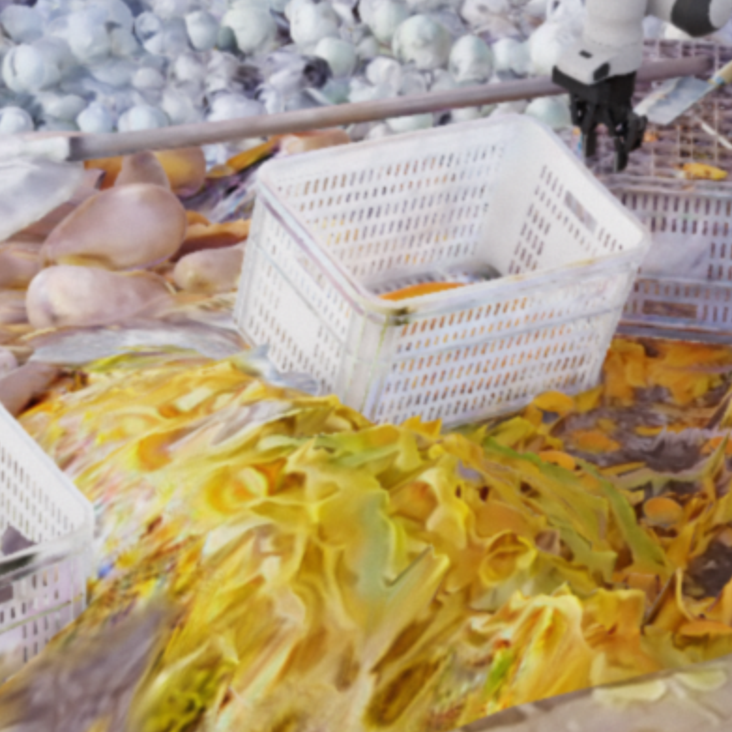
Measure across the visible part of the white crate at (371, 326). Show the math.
Real size ~ 64.4 cm
Edge pixels: (232, 317), (651, 237)
Apparent size = sqrt((651 - 232)**2 + (317 - 237)**2) = 427 px
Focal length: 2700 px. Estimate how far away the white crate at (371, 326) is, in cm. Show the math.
Distance from the camera = focal length * real size / apparent size = 2700 * 64.4 / 427 = 407.2 cm
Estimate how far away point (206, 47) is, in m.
4.86
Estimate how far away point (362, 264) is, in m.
4.23
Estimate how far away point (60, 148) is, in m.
4.24
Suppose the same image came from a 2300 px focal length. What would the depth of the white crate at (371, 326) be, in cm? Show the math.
Distance from the camera = focal length * real size / apparent size = 2300 * 64.4 / 427 = 346.9 cm
